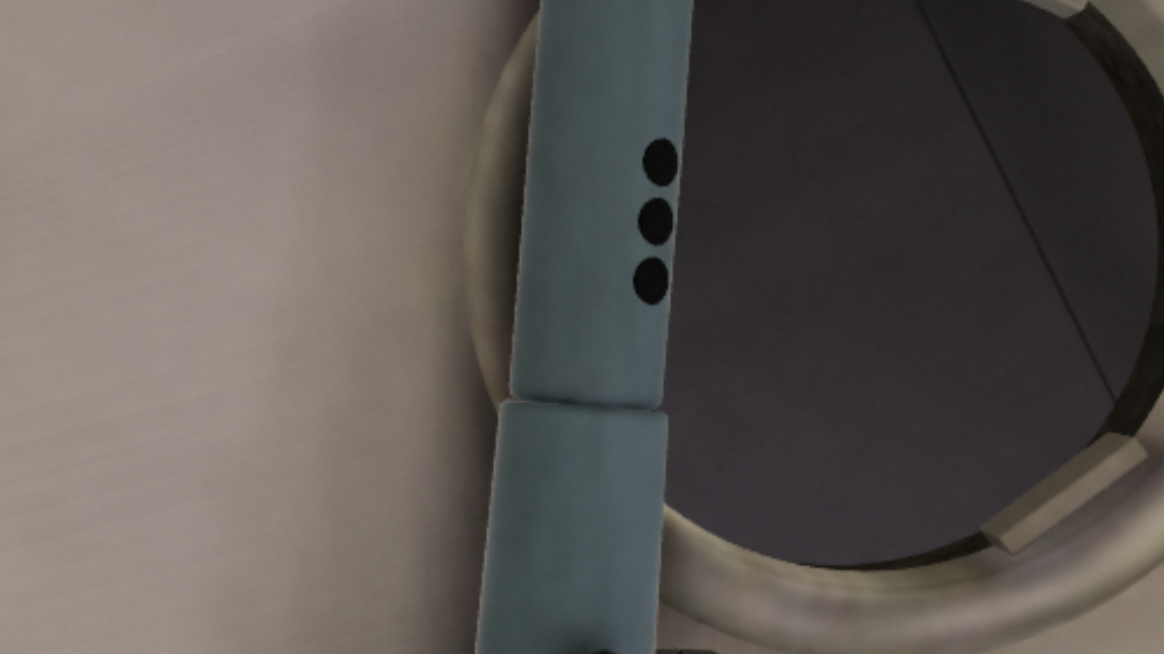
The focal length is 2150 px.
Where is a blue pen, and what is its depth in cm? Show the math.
Position in the image: (587, 205)
Edge pixels: (535, 68), (686, 79)
Apparent size = sqrt((686 - 535)^2 + (79 - 68)^2) = 151 px
Real size: about 1.2 cm
Depth = focal length * real size / apparent size = 2150 * 1.2 / 151 = 17.1 cm
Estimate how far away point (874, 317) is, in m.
0.92
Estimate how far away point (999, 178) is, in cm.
91.0
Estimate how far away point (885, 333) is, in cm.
91.7
